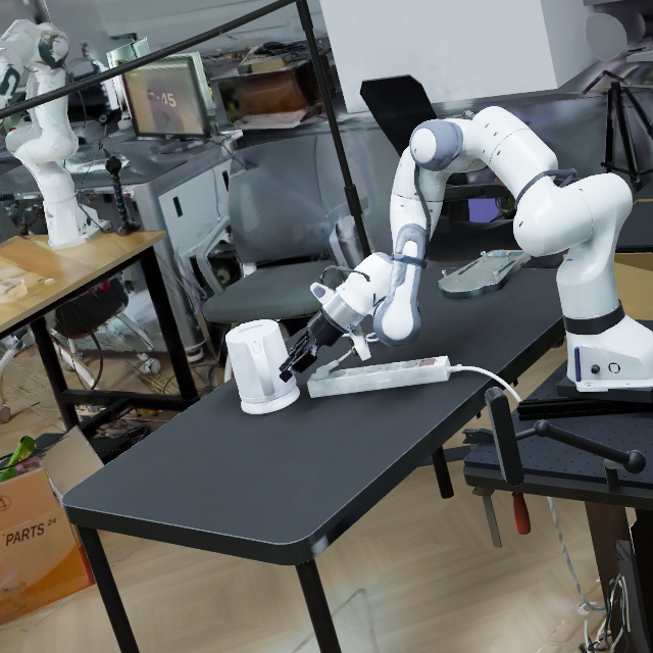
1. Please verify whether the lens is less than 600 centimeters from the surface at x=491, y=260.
yes
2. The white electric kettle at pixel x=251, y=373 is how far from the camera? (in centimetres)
308 centimeters
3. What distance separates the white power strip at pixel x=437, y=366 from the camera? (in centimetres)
301 centimeters
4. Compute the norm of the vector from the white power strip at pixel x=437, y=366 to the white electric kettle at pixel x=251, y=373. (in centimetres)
42 centimeters
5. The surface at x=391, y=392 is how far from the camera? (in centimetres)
304 centimeters
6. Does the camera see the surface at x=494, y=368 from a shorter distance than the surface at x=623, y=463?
no
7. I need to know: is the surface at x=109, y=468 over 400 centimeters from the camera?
no
